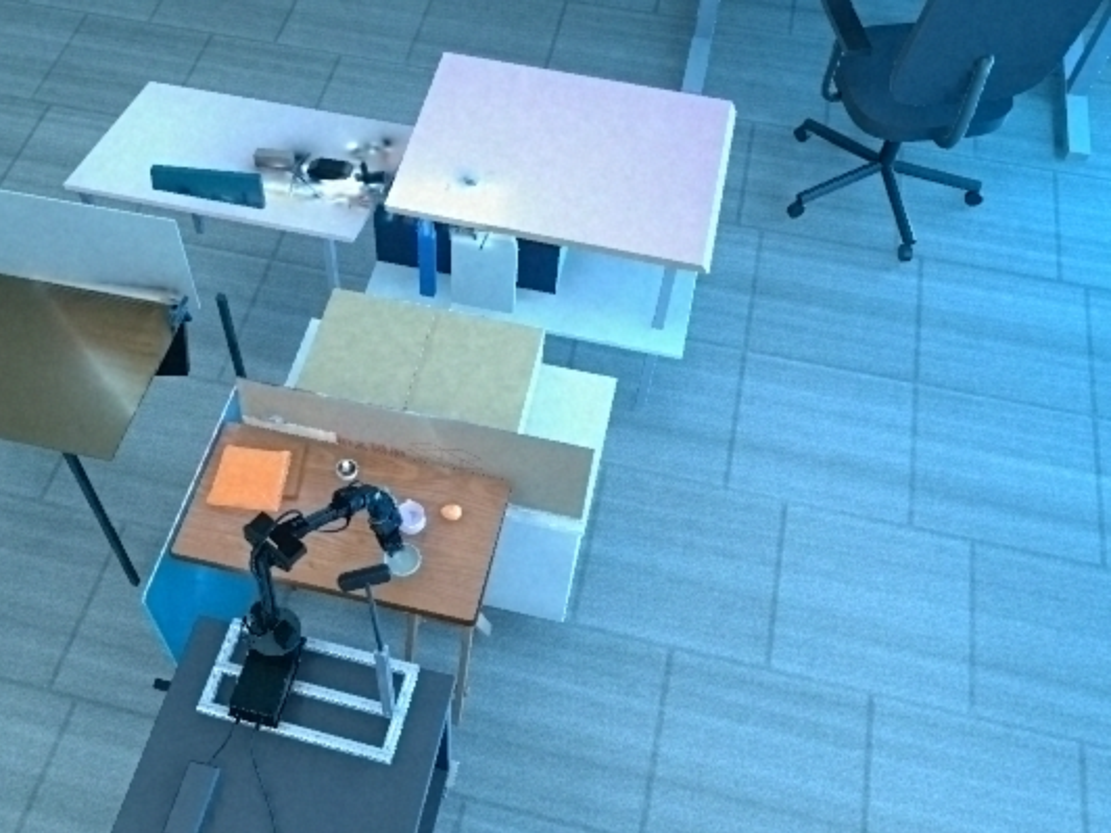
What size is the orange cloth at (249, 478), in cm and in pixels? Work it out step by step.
Actual size ≈ 14.1 cm
Edge pixels: (217, 475), (283, 482)
Apparent size = √((283 - 217)² + (482 - 475)²) = 66 px
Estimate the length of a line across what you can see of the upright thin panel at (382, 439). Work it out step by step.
Actual size ≈ 75.3 cm
Edge pixels: (240, 408), (588, 484)
Apparent size = √((588 - 240)² + (484 - 408)²) = 356 px
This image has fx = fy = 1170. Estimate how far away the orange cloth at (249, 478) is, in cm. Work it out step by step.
Depth = focal length × actual size / apparent size = 1170 × 14.1 / 66 = 250.0 cm
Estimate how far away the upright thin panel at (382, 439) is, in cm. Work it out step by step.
Depth = focal length × actual size / apparent size = 1170 × 75.3 / 356 = 247.5 cm
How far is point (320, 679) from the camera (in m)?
2.251
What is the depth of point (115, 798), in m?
2.790
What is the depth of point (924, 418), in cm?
337.1
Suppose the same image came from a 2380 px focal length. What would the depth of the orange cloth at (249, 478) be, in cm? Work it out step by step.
Depth = focal length × actual size / apparent size = 2380 × 14.1 / 66 = 508.5 cm
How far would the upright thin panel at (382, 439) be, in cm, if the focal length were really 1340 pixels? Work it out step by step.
Depth = focal length × actual size / apparent size = 1340 × 75.3 / 356 = 283.4 cm
